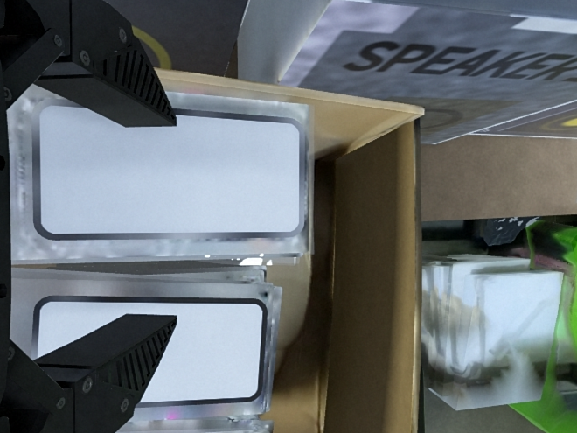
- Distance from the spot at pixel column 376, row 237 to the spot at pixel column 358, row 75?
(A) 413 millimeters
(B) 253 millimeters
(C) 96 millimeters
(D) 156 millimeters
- (D) 156 millimeters
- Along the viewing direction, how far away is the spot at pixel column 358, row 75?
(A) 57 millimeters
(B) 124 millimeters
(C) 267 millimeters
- (C) 267 millimeters
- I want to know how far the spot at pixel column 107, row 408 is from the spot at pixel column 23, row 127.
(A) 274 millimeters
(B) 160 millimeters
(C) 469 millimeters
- (B) 160 millimeters
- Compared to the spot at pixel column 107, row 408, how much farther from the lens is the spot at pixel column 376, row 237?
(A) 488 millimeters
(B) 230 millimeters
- (B) 230 millimeters
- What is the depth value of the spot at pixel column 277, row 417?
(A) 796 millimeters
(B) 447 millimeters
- (B) 447 millimeters
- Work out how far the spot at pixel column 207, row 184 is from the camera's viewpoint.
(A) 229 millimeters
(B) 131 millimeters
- (A) 229 millimeters
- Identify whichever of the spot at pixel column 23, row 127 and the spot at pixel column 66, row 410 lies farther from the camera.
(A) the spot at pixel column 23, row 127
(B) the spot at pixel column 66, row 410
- (A) the spot at pixel column 23, row 127
